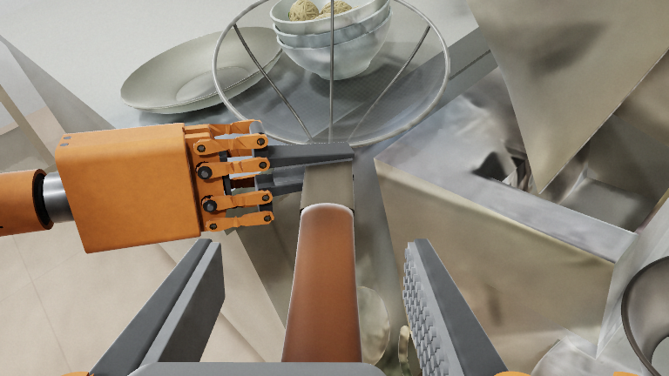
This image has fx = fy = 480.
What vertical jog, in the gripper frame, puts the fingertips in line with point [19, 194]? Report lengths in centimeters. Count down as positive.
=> 3.1
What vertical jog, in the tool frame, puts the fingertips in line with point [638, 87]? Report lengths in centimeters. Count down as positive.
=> -2.9
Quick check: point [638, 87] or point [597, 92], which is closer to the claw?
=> point [597, 92]
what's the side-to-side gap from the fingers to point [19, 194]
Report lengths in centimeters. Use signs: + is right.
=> -20.1
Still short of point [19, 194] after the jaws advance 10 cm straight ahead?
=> Yep.
